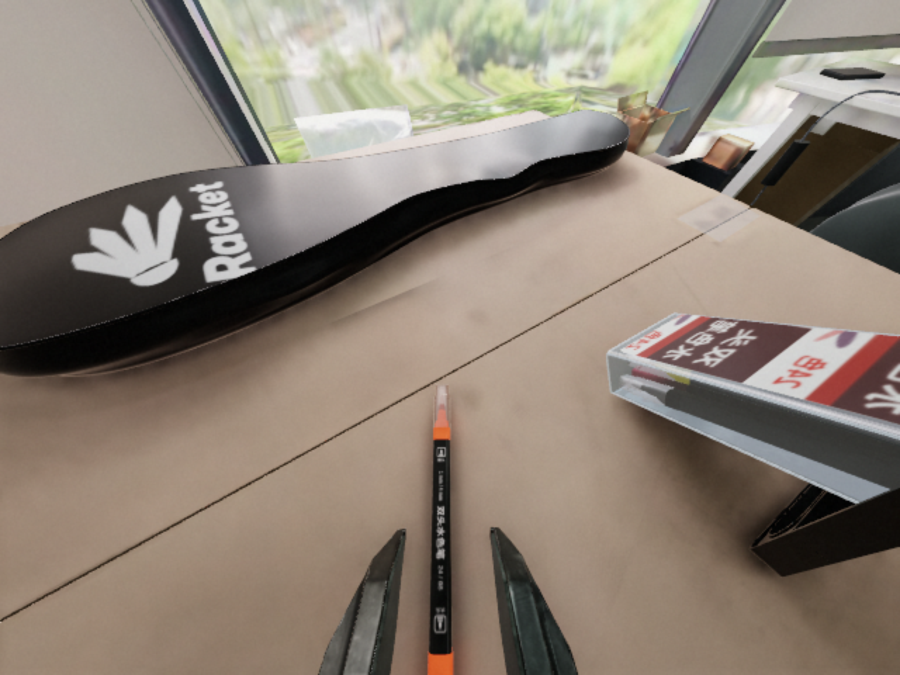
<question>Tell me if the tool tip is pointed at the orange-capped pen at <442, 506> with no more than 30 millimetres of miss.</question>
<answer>Yep</answer>
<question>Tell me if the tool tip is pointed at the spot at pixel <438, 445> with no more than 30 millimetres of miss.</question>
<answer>Yep</answer>
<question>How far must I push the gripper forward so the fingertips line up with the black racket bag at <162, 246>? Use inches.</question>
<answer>I'd say 5 inches.</answer>
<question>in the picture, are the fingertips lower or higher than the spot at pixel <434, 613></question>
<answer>The fingertips are higher in the picture.</answer>
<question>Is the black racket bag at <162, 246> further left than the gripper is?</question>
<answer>Yep</answer>
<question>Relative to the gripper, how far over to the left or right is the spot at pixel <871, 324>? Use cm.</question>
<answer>Just about 36 centimetres right.</answer>
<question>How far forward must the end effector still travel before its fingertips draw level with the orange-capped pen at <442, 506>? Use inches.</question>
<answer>1 inch in the pointing direction.</answer>
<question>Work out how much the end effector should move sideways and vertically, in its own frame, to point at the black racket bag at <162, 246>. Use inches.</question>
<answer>Go 8 inches left and 5 inches up.</answer>
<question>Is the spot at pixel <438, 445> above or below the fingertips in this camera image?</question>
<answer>In the camera image, the spot at pixel <438, 445> is above the fingertips.</answer>
